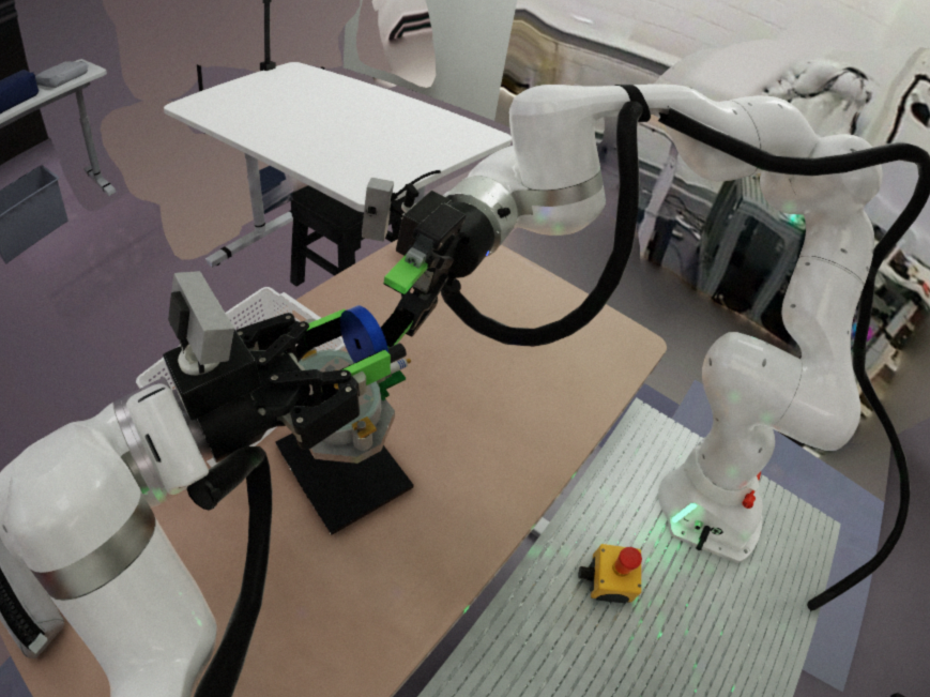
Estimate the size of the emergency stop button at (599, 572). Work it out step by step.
Real size ≈ 10.3 cm
Opposite edges: (577, 572), (641, 574)
Size in pixels = √((641 − 577)² + (574 − 572)²) = 64 px
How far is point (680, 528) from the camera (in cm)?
92.2
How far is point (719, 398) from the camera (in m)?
0.722
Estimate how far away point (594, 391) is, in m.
0.944
